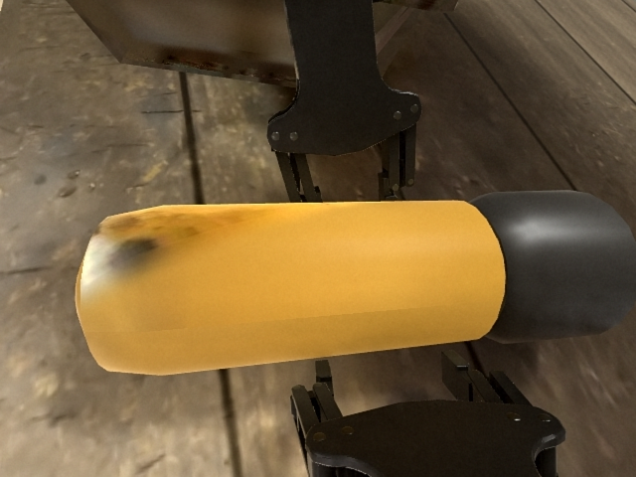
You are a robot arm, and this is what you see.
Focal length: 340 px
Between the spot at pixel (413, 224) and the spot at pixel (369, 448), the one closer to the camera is the spot at pixel (369, 448).
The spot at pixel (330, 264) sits 5.7 inches from the camera.
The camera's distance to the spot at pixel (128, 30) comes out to 12.2 inches.
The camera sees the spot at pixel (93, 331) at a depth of 5.3 inches.
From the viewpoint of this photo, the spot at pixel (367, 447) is 4.3 inches away.
